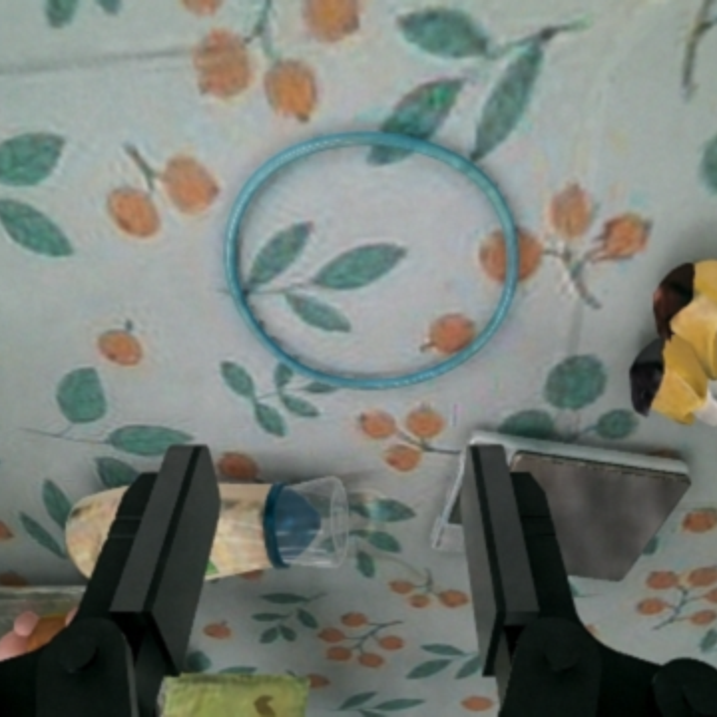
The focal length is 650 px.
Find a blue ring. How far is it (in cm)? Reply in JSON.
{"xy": [232, 277], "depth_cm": 29.3}
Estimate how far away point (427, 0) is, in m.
0.226
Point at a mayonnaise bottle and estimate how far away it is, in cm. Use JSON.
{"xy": [257, 542], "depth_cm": 35.4}
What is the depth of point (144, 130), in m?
0.257
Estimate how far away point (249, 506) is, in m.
0.356
